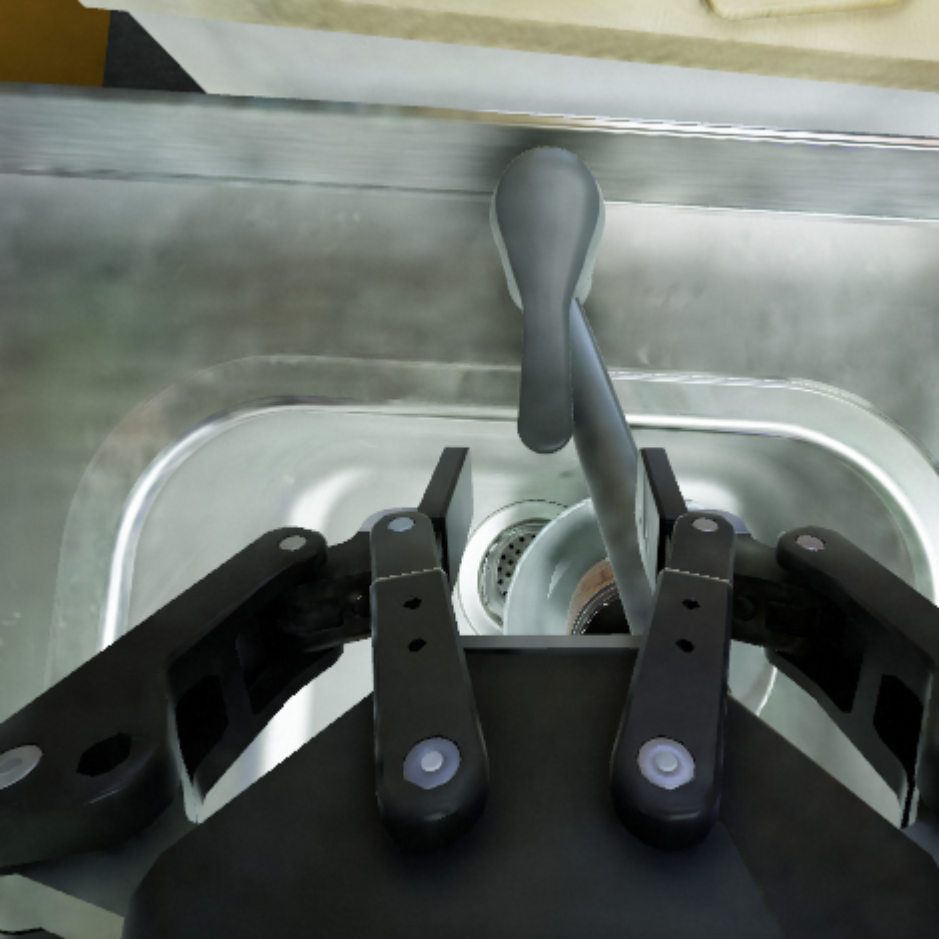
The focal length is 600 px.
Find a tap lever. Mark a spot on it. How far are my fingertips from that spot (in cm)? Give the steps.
Where the fingertips would meet: pixel (555, 479), depth ~ 16.5 cm
Tap lever: pixel (562, 222), depth ~ 20.8 cm
Forward = object depth - fingertip depth = 20.8 - 16.5 = 4.3 cm
Right of the fingertips ~ 0.2 cm
Down from the fingertips ~ -8.3 cm
Total distance = sqrt(forward**2 + right**2 + down**2) = sqrt(4.3**2 + 0.2**2 + (-8.3)**2) = 9.3 cm
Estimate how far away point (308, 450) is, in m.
0.419
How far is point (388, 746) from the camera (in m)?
0.066
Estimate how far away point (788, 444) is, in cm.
32.4
